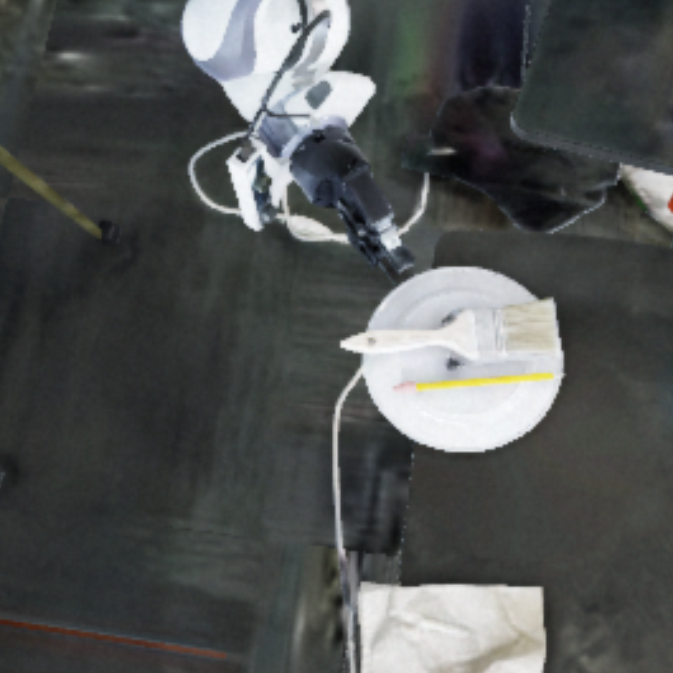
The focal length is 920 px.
Distance of the white plate seen at (x=438, y=422) relative to the paint brush seen at (x=478, y=336)? Tell me briefly.
=> My estimate is 9.1 centimeters.
What's the spatial distance between the spot at (x=554, y=36) and the spot at (x=476, y=224)? Tell me briefly.
=> That's roughly 79.0 centimeters.
Tell me the distance between the spot at (x=575, y=501) and the spot at (x=222, y=74). Tell me briefly.
=> Somewhere around 53.0 centimeters.
farther from camera: the paint brush seen at (x=478, y=336) or the spot at (x=21, y=196)? Tell me briefly.
=> The farther one is the spot at (x=21, y=196).
Report the depth value at the white plate seen at (x=438, y=422). Tell me briefly.
=> Roughly 88.8 centimeters.
